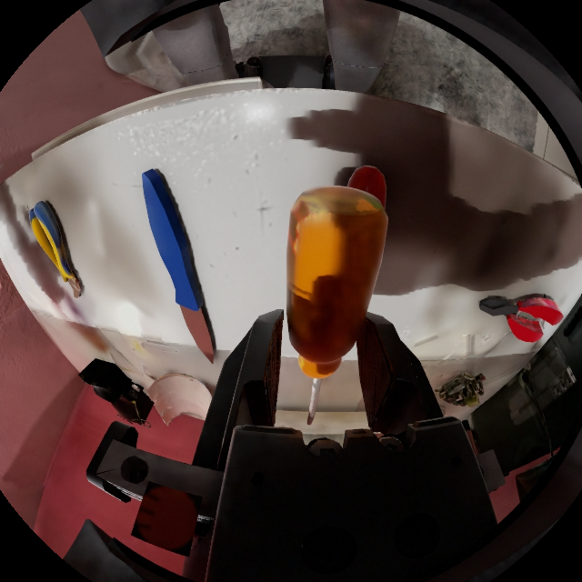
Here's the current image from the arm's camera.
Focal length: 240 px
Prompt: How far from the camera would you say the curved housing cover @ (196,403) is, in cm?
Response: Roughly 34.7 cm

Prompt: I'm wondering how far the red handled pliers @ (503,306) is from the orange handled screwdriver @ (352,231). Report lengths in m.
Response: Roughly 0.205 m

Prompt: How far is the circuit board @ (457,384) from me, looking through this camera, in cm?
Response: Roughly 25.4 cm

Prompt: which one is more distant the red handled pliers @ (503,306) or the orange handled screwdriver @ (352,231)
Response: The red handled pliers

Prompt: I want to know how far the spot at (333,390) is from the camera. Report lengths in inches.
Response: Roughly 10.9 in

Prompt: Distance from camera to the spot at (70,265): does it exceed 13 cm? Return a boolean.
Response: True

